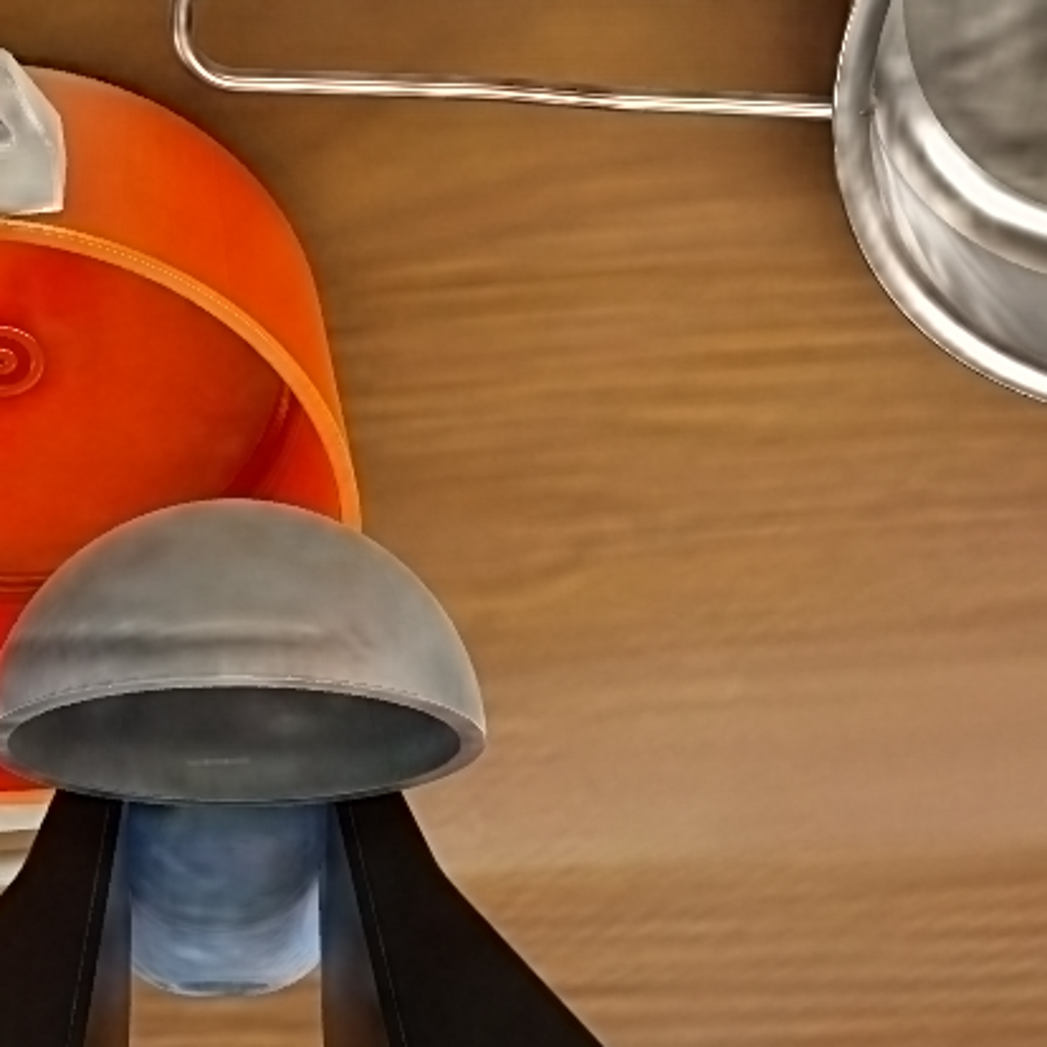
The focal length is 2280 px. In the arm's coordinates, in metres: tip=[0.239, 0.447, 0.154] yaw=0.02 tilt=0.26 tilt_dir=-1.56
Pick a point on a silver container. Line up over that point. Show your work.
Silver container: pixel (972, 1)
Where the gripper would land: (224, 203)
Error right in the picture ≈ 0.083 m
Error up in the picture ≈ 0.025 m
Picture right, in the arm's axes = (cos(yaw), sin(yaw)) = (cos(0.02), sin(0.02)) = (1.000, 0.020)
Picture up, in the arm's axes = (-sin(yaw), cos(yaw)) = (-0.020, 1.000)
Move = error right · picture right + error up · picture up = 0.083 · (1.000, 0.020) + 0.025 · (-0.020, 1.000) = (0.083, 0.027) m
Goal = tip + move = (0.239, 0.447) + (0.083, 0.027) = (0.322, 0.474) m
Distance to move = √(0.083² + 0.027²) = 0.087 m
Lined up already (within 0.02 m)? 0.087 ≥ 0.02, so no
